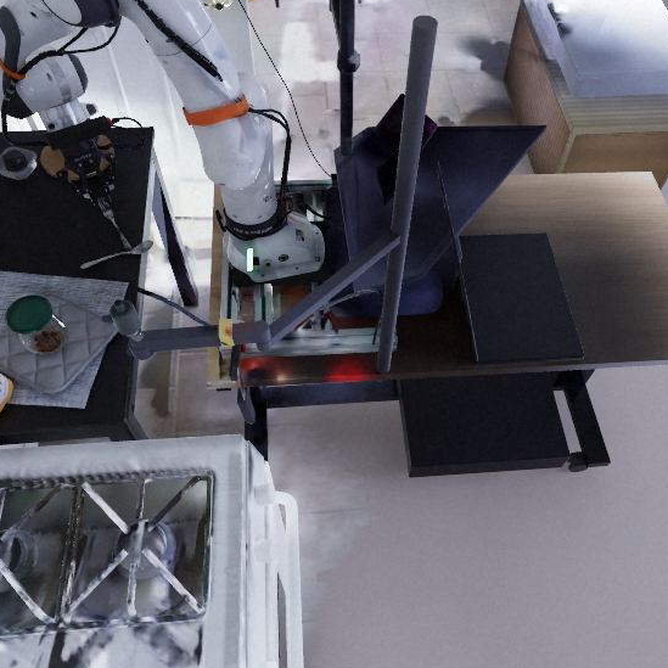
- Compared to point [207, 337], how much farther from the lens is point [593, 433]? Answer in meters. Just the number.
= 1.09
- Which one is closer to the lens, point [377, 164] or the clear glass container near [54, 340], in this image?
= clear glass container near [54, 340]
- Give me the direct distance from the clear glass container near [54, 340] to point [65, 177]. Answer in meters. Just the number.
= 0.40
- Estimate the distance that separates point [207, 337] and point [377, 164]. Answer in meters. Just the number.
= 0.83
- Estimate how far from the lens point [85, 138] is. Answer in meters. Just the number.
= 1.41
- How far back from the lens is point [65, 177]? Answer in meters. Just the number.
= 1.49
